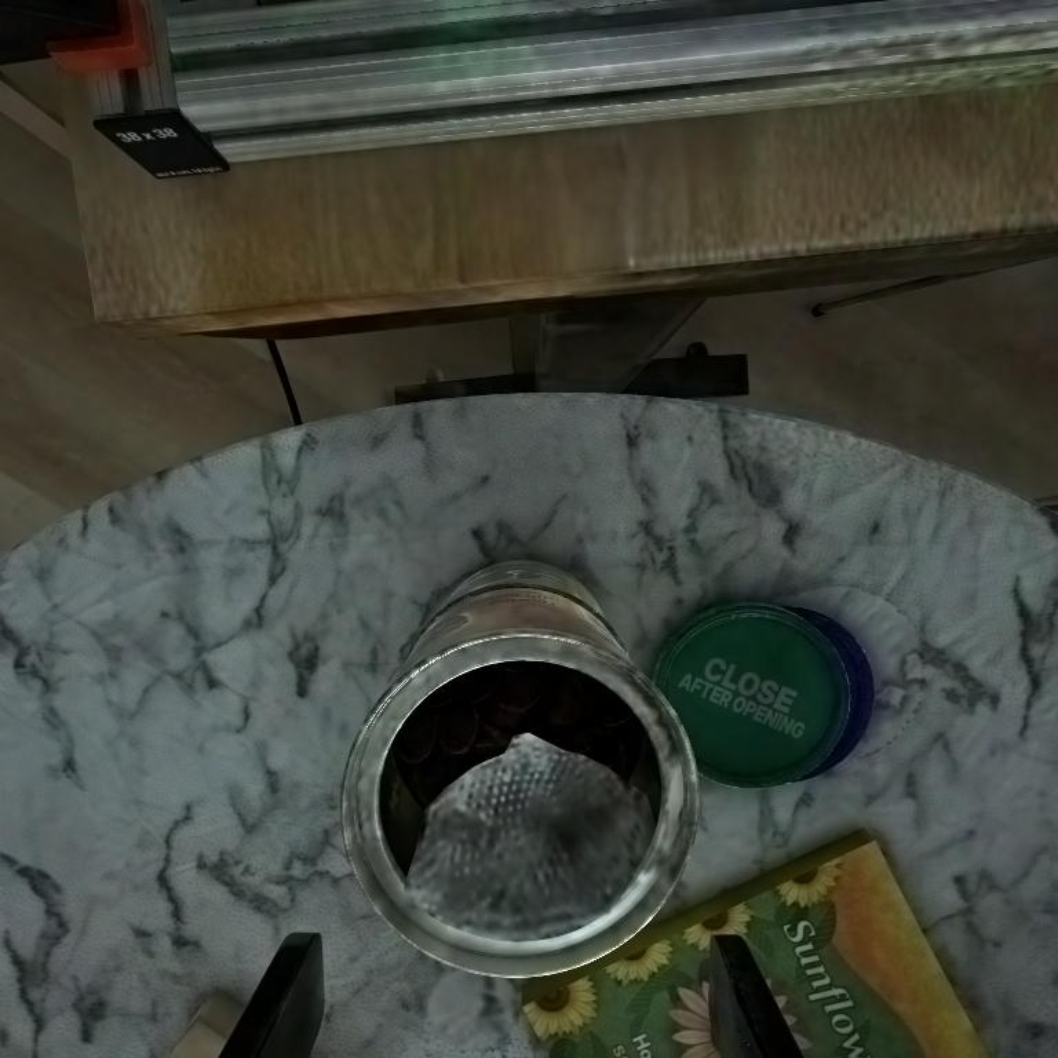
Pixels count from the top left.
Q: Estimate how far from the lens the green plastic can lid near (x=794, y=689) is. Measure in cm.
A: 23.0 centimetres.
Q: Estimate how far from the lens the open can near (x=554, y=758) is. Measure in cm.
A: 14.0 centimetres.
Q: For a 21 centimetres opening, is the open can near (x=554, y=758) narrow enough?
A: Yes.
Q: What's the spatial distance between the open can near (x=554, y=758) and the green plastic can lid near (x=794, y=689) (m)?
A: 0.147 metres.
